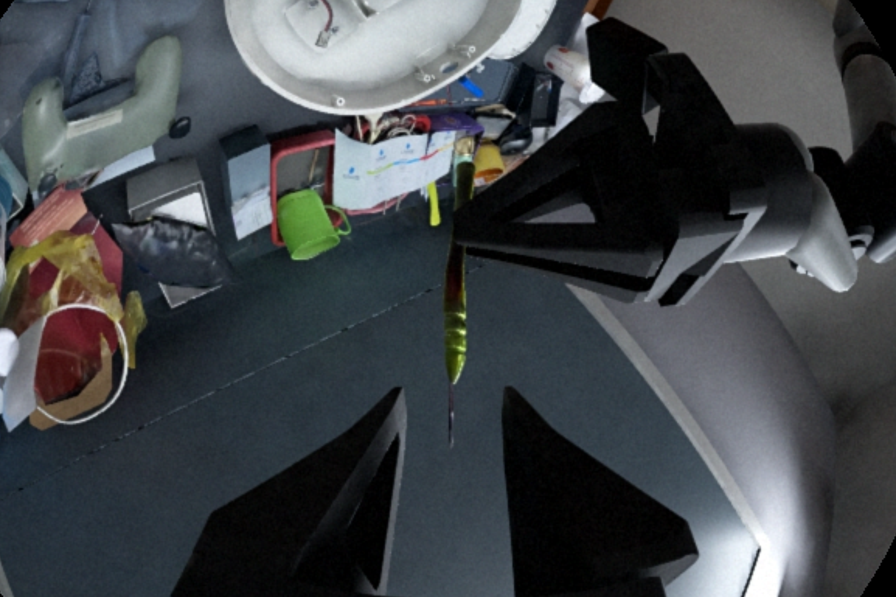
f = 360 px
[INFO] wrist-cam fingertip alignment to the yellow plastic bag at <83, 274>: Left 34.4 cm, up 0.4 cm
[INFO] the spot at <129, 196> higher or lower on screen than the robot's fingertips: Higher
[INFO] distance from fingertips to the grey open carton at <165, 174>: 42.5 cm
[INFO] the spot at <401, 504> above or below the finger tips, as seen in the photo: Below
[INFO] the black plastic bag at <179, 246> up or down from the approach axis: Down
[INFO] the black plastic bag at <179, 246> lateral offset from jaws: Left 33.1 cm
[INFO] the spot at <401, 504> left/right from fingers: Left 5.9 cm
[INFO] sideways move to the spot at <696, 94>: Right 7.3 cm
